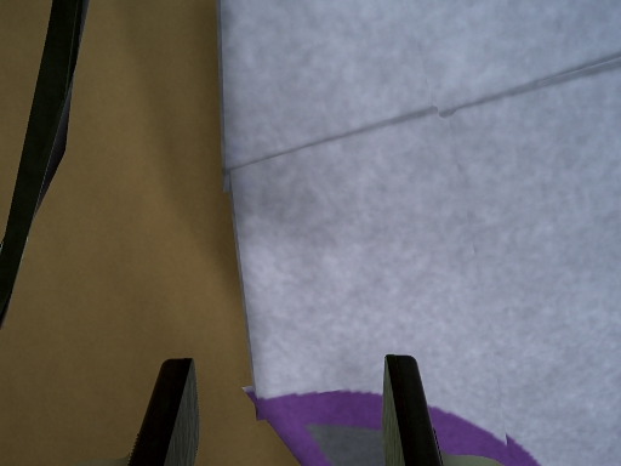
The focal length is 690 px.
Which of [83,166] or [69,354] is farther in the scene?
[69,354]

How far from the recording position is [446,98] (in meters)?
0.153

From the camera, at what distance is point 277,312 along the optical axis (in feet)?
0.600

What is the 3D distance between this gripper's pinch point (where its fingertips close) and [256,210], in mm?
44

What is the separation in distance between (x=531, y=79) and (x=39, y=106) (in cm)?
10.8

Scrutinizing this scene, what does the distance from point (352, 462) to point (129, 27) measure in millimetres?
156

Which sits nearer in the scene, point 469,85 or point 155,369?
point 469,85

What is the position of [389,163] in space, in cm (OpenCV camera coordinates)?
(1.9, -1.6, 16.1)

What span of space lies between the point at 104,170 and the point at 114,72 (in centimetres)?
3.7

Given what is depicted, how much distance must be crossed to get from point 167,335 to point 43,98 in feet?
0.712

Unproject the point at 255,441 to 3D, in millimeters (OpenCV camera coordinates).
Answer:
(-26, 96, 317)

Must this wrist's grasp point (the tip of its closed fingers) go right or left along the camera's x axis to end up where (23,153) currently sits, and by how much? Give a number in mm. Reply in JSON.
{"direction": "left", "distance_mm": 29}

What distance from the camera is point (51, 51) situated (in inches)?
3.09

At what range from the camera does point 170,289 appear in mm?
275

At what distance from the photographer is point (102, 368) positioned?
29.6 cm

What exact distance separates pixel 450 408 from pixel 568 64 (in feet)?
0.336

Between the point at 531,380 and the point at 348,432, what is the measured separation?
0.182 ft

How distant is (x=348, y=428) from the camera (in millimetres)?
204

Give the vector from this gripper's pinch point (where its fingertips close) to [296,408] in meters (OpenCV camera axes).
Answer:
(0.000, 0.018, 0.052)

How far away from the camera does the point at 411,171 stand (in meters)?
0.162

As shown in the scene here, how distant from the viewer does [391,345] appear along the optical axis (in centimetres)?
18.8

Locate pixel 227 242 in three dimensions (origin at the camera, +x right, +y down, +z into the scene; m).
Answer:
(-0.032, 0.003, 0.263)

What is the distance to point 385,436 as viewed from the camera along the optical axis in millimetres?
143

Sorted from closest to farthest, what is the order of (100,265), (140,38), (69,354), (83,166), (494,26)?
1. (494,26)
2. (140,38)
3. (83,166)
4. (100,265)
5. (69,354)

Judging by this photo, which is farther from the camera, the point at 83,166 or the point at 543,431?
the point at 83,166

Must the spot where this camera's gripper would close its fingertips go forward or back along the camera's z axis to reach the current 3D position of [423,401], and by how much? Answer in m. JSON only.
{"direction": "back", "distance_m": 0.021}

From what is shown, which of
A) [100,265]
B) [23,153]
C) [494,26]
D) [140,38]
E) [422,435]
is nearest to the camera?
[23,153]
